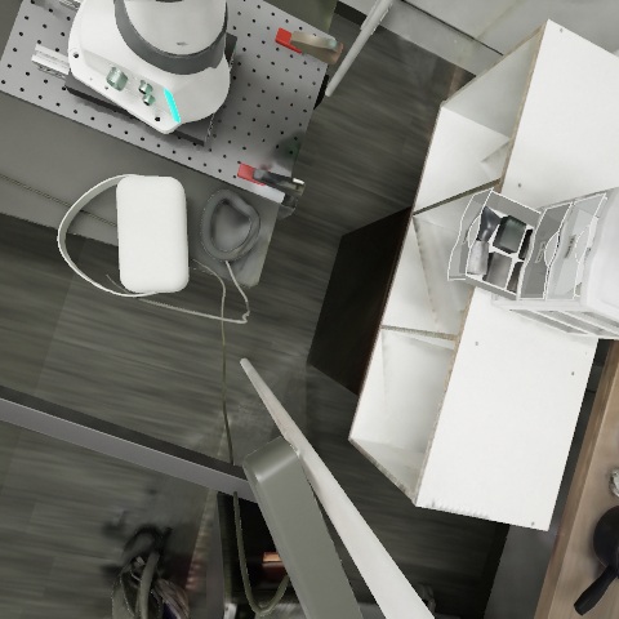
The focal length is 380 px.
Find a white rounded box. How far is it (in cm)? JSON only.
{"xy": [148, 203], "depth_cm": 53.5}
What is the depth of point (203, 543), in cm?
143.9
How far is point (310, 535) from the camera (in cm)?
25.0
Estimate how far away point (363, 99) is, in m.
1.506
